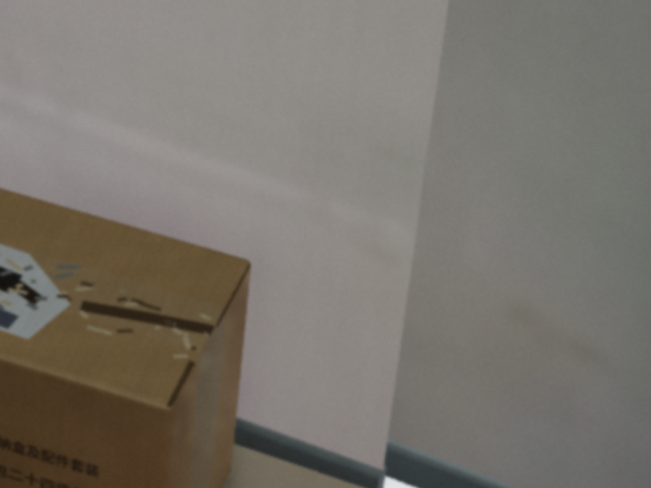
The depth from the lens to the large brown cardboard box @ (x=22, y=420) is 2.46 m.
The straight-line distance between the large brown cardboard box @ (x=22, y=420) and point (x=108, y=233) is 0.16 m.
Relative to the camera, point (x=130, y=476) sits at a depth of 2.46 m.
